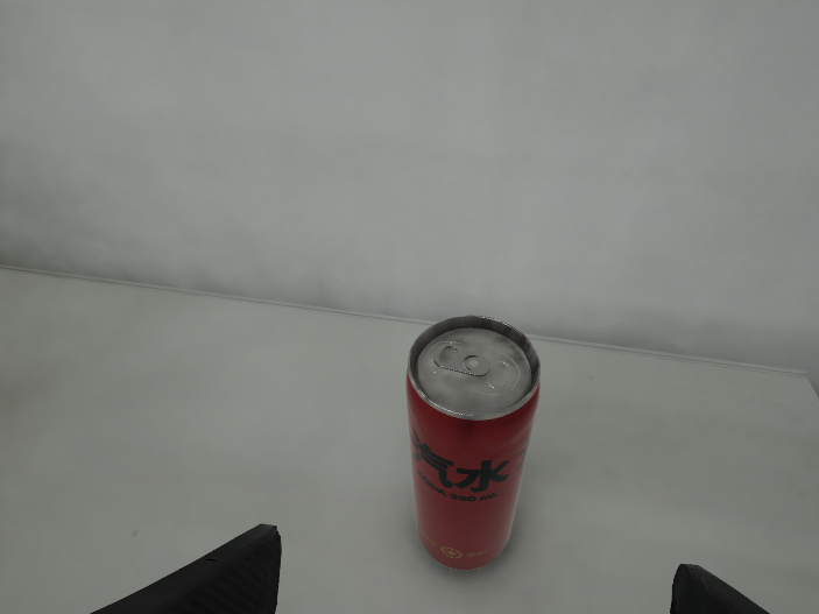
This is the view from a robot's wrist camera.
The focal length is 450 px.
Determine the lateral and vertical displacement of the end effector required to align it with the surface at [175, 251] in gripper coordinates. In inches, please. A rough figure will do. Left 11 in, then up 4 in
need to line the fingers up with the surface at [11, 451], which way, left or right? Left
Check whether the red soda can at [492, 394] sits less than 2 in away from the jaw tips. No
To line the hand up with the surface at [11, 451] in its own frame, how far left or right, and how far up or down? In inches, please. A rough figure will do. Left 13 in, then down 2 in
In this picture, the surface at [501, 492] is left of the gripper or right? Right
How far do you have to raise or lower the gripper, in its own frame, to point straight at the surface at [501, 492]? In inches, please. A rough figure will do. Down 1 in
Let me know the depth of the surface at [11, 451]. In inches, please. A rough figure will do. 12 in
